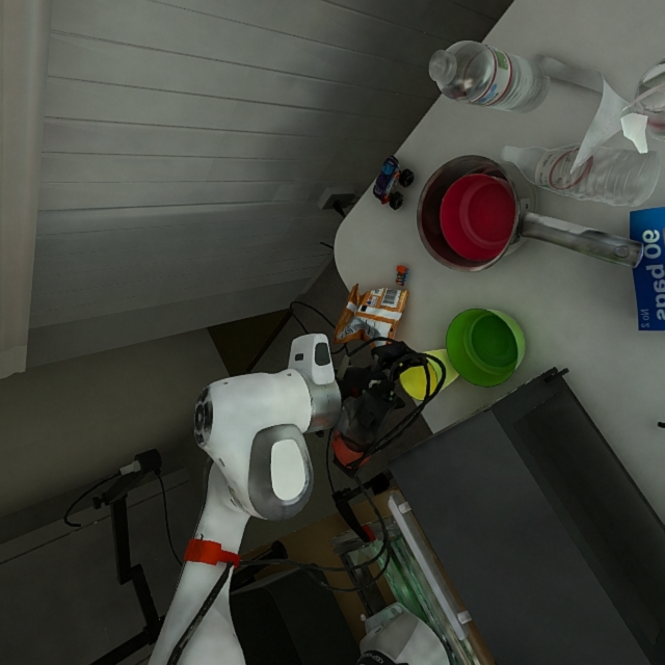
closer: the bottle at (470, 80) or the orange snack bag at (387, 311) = the bottle
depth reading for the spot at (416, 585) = 1002 mm
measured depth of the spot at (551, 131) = 628 mm
